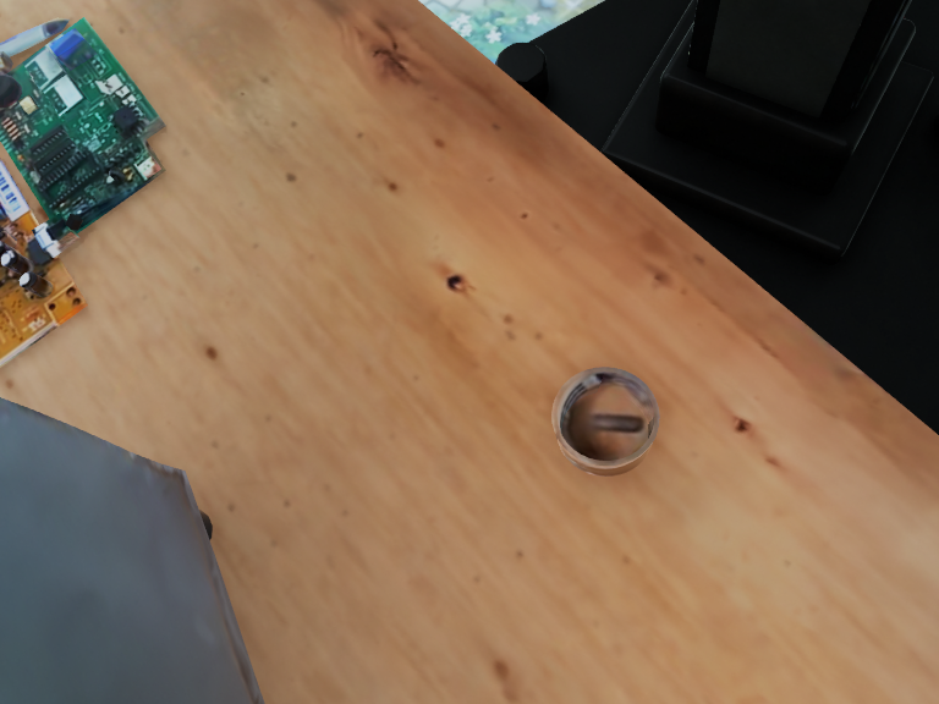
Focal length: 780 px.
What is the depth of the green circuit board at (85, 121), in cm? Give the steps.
Physical size ≈ 7.9 cm
Opposite edges: (18, 169), (136, 85)
Size in pixels = √((136 - 18)² + (169 - 85)²) = 145 px
Depth = focal length × physical size / size in pixels = 780 × 7.9 / 145 = 42.5 cm
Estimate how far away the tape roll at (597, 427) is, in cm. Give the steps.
Physical size ≈ 4.5 cm
Opposite edges: (579, 469), (628, 372)
Size in pixels = √((628 - 579)² + (469 - 372)²) = 109 px
Depth = focal length × physical size / size in pixels = 780 × 4.5 / 109 = 32.2 cm
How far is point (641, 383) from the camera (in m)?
0.320
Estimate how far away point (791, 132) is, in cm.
67.5
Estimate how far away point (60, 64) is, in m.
0.453
